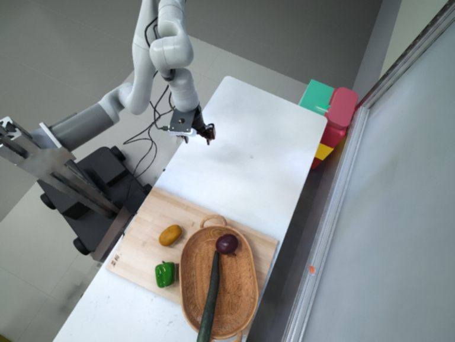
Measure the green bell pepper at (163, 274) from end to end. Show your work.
Physical span ~ 7.2 cm
Opposite edges: (155, 274), (175, 274)
Span in the image = 175 - 155 = 20 px
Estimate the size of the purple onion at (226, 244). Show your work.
Physical span ~ 8.6 cm
Opposite edges: (215, 243), (238, 245)
Span in the image = sqrt((238 - 215)**2 + (245 - 243)**2) = 23 px
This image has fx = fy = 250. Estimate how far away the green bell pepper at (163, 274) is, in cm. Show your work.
Distance = focal length * physical span / span in the image = 250 * 7.2 / 20 = 90.0 cm
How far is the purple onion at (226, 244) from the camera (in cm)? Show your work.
Distance = focal length * physical span / span in the image = 250 * 8.6 / 23 = 93.5 cm
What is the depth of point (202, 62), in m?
2.10
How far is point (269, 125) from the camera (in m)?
1.25
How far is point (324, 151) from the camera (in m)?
1.55
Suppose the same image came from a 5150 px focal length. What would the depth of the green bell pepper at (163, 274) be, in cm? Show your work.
Distance = focal length * physical span / span in the image = 5150 * 7.2 / 20 = 1854.0 cm
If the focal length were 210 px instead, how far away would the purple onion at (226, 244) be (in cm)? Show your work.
Distance = focal length * physical span / span in the image = 210 * 8.6 / 23 = 78.5 cm
